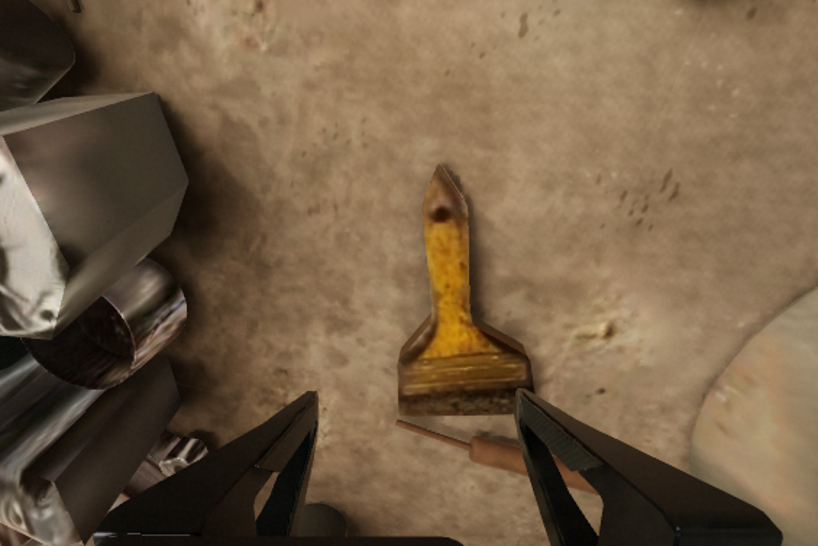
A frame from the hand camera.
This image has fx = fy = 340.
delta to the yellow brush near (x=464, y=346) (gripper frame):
right 36 mm, down 26 mm, forward 91 mm
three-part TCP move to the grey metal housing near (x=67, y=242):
left 158 mm, up 66 mm, forward 24 mm
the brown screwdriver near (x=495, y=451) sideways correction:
right 64 mm
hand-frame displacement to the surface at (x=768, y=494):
right 210 mm, down 92 mm, forward 40 mm
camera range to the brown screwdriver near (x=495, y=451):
257 mm
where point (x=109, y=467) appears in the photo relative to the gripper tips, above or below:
below
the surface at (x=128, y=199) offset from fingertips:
left 159 mm, up 81 mm, forward 64 mm
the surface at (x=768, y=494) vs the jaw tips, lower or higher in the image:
lower
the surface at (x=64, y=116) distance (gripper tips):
218 mm
